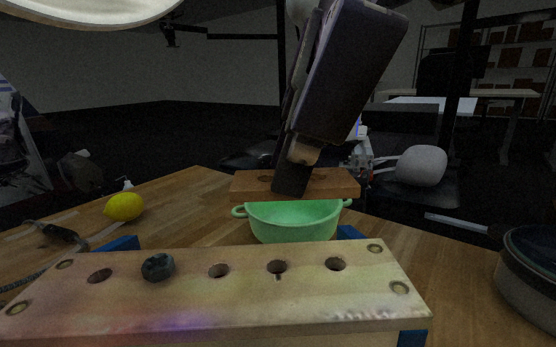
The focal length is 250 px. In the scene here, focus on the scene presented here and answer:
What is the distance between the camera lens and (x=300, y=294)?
0.152 metres

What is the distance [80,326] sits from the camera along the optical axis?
13.8 centimetres

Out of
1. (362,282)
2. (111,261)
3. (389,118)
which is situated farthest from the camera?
(389,118)

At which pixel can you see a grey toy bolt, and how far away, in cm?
(163, 264), 17.2 cm

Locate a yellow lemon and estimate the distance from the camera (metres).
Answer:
[118,204], 0.442 metres

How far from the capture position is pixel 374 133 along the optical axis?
3.433ft

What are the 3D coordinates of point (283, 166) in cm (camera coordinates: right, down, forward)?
(0.3, -0.4, 15.6)

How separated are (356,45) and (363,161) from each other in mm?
571

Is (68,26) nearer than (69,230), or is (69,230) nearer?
(68,26)

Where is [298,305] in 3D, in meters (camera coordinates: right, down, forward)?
(0.012, 0.076, 0.145)

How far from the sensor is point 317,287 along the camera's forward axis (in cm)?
15.7

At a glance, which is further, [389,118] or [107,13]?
[389,118]

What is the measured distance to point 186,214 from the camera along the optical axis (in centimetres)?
48.8

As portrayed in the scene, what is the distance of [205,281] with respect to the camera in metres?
0.165

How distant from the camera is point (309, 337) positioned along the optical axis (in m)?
0.141

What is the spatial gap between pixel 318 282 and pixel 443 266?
26.6cm

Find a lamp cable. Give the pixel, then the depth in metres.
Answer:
(61, 236), 0.407 metres

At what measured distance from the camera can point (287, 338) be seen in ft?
0.463

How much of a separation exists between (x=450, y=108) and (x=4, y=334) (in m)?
0.800

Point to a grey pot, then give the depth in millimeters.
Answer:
(542, 310), 244 millimeters

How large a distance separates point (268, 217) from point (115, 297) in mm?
316
